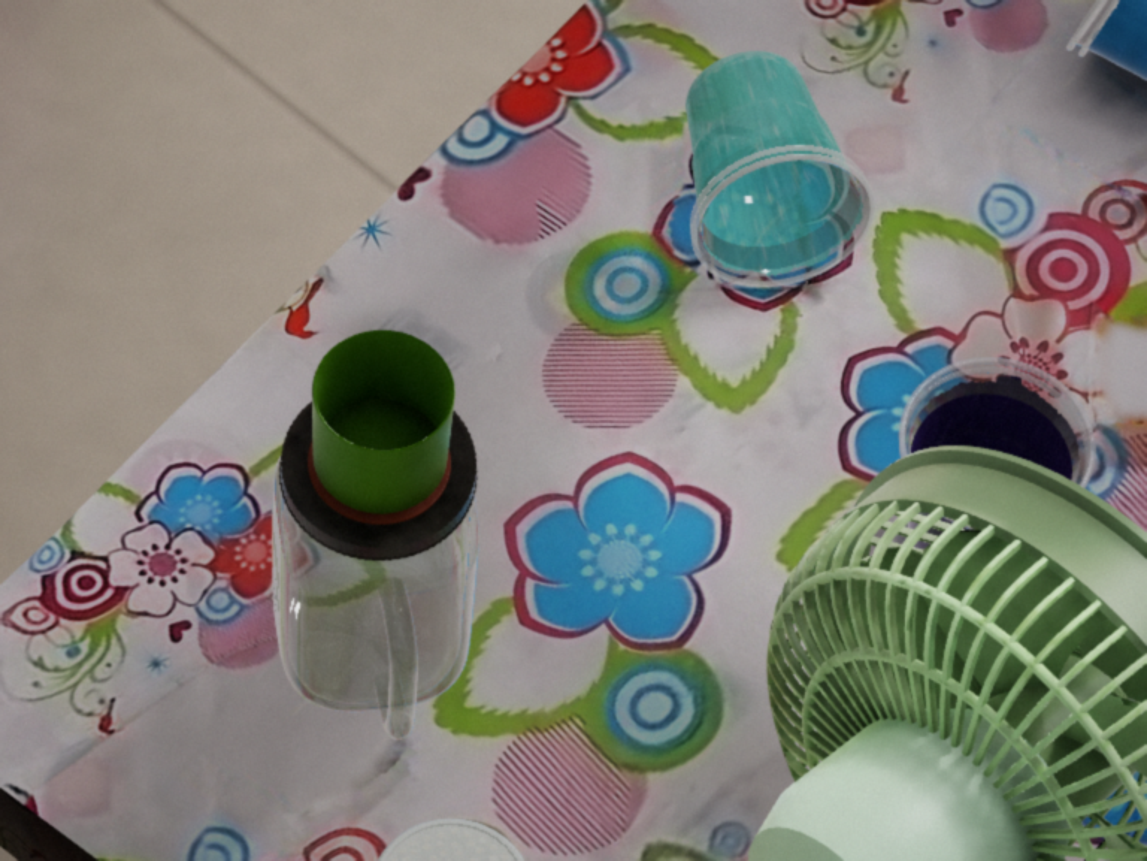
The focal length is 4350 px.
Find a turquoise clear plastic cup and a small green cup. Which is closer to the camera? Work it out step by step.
Turquoise clear plastic cup: at (775, 169), depth ~ 187.1 cm
Small green cup: at (356, 425), depth ~ 163.0 cm
Comparison: 163.0 < 187.1
Closer to the camera: small green cup
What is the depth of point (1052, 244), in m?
1.87
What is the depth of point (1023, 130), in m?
1.90
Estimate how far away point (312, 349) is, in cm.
181.5
